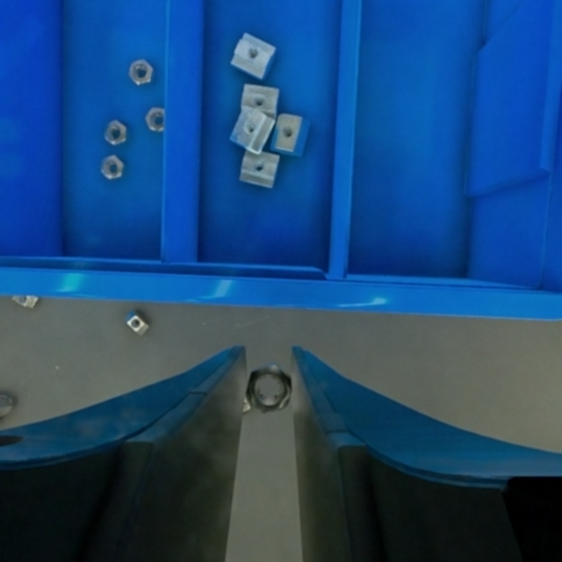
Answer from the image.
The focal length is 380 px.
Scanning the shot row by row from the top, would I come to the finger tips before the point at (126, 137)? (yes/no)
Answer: no
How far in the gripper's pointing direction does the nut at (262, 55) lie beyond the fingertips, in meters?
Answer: 0.174 meters
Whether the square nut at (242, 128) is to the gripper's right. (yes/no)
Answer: no
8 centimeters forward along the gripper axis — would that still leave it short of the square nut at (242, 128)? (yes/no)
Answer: yes
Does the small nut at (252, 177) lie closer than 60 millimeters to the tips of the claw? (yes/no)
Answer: no
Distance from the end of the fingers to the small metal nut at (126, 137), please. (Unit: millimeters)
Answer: 178 millimeters
